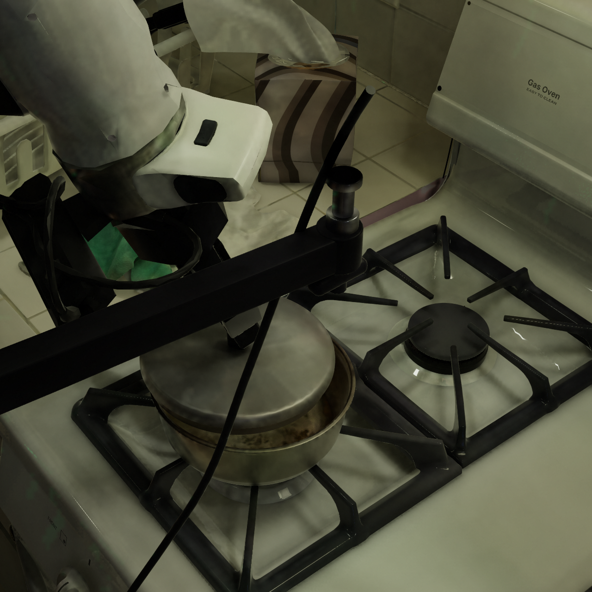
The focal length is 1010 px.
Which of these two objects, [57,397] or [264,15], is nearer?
[57,397]

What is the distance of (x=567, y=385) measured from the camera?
917 millimetres

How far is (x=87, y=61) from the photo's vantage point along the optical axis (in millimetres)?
546

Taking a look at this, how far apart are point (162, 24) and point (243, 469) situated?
682 millimetres

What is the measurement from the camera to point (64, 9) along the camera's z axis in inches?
20.72

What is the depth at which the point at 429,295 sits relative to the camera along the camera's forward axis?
977 millimetres

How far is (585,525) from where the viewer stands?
806 millimetres

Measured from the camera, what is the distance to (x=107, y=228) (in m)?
1.06

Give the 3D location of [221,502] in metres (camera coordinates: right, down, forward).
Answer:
(-0.062, 0.172, 0.843)

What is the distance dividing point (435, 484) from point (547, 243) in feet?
1.16

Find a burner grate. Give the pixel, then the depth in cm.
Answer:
(367, 520), 79.6 cm

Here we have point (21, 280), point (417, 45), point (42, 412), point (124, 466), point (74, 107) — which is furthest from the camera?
point (417, 45)

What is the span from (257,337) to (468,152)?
646 mm

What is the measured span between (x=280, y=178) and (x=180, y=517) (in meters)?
0.61

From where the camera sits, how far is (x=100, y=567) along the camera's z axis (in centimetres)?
79.9

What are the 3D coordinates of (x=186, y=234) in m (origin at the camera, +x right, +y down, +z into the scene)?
(-0.068, -0.038, 0.630)

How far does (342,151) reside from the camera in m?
1.11

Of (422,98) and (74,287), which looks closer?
(74,287)
